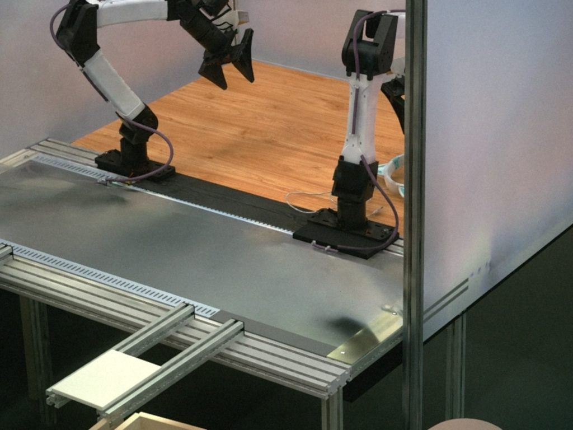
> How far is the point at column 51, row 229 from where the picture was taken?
3.95 metres
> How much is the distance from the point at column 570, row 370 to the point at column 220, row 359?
1.66 metres
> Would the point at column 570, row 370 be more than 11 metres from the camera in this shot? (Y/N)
N
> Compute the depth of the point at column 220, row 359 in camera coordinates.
3.46 metres
